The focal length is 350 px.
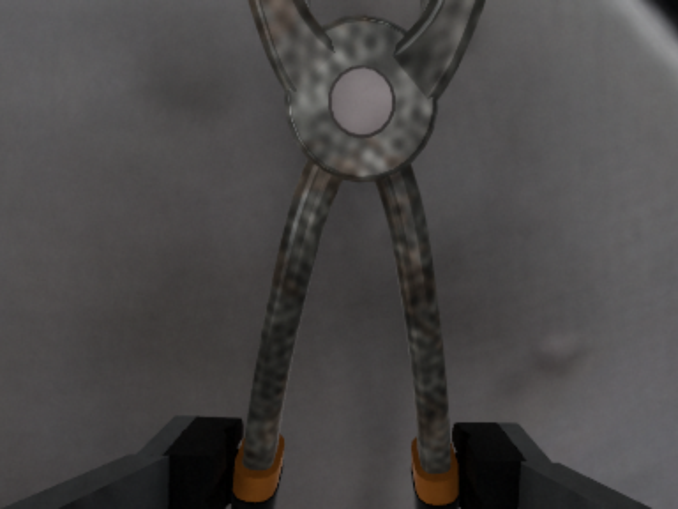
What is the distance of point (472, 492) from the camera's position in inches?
2.80

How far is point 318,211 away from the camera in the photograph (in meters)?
0.06

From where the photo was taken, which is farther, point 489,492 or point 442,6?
point 489,492

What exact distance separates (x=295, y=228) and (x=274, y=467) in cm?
5.1

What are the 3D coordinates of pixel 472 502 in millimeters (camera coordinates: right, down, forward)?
(27, 50, 69)

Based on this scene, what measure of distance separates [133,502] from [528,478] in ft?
0.23

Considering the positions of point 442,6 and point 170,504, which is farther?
point 170,504

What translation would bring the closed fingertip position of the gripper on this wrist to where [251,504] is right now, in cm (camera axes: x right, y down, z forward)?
(-2.0, 0.4, -1.3)

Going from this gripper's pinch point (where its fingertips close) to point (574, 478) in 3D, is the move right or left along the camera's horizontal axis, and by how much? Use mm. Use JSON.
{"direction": "right", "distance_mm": 39}

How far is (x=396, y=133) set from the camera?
5.1 cm

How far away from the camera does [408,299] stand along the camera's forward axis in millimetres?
61

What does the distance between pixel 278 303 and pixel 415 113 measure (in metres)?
0.04

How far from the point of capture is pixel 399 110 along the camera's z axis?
50mm

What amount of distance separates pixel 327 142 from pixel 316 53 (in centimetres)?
1.2

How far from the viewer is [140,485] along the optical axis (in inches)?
2.52

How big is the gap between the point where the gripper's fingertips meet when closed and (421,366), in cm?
3.6

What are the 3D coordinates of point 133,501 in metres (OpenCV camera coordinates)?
(-0.035, 0.042, 0.063)

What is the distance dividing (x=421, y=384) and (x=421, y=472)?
2.2cm

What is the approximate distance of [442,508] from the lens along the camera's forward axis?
71mm

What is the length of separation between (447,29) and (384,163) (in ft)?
0.06

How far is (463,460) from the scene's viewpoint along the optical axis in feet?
0.25

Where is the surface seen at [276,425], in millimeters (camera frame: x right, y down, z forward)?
(-12, 34, 71)

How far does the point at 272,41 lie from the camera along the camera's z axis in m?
0.05
